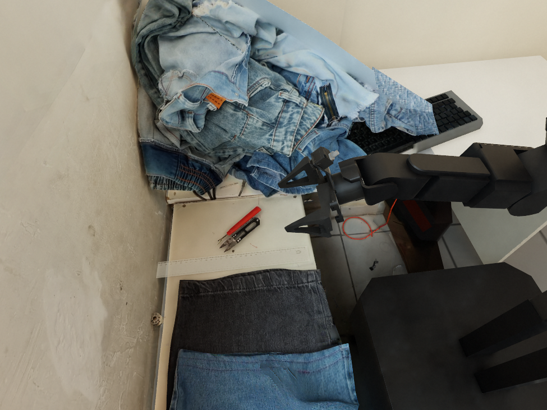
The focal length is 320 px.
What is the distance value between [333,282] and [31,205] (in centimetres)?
123.4

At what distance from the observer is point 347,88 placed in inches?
26.73

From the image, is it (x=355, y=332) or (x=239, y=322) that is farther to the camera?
(x=355, y=332)

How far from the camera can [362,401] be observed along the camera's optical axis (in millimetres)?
1117

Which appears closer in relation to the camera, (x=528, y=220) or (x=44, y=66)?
(x=44, y=66)

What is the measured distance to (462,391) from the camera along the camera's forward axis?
2.986 ft

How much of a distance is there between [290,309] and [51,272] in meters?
0.379

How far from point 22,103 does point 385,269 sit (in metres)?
1.387

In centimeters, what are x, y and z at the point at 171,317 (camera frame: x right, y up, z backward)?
(-18.4, -20.3, -57.4)

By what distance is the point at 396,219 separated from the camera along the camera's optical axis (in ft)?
4.642

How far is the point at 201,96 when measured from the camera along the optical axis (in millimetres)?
543

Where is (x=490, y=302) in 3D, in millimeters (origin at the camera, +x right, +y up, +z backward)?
(715, -322, -1057)

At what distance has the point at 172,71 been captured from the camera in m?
0.567

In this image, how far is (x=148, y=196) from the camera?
0.625 meters

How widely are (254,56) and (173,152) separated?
28.3 centimetres

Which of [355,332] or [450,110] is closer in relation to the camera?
[450,110]

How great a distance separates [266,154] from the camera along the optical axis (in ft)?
2.238
